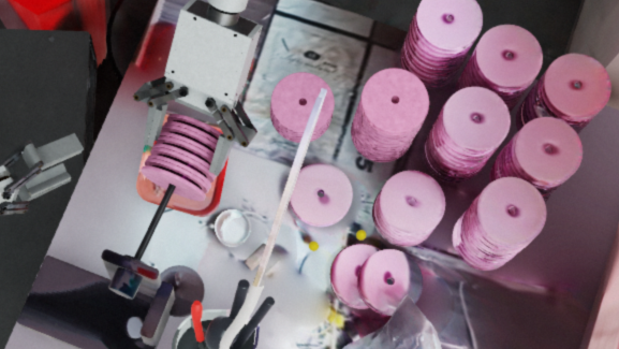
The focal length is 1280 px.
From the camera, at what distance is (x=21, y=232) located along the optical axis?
1910mm

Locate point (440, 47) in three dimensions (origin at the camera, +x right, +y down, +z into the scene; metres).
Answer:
(0.172, -0.167, 1.684)

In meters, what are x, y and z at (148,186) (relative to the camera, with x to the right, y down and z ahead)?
(-0.223, 0.016, 1.765)

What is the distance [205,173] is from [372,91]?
9.77 inches

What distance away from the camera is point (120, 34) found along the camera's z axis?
7.095 feet

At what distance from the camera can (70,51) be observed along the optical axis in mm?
1990

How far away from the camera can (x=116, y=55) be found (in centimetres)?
214.0

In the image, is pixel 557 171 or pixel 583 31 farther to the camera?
pixel 583 31

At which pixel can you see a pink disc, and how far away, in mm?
(322,180), 1771 mm

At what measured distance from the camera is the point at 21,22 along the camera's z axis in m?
2.102

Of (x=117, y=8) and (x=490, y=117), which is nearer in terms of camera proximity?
(x=490, y=117)

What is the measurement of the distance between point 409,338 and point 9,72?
0.775 m

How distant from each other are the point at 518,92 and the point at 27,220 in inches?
29.78

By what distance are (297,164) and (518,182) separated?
1.897 ft

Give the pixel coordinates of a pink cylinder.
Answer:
(520,233)

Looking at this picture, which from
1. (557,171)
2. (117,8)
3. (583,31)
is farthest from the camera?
(583,31)

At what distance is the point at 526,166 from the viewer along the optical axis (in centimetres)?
164.2

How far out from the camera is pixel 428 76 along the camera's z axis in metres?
1.792

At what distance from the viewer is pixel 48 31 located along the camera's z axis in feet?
6.548
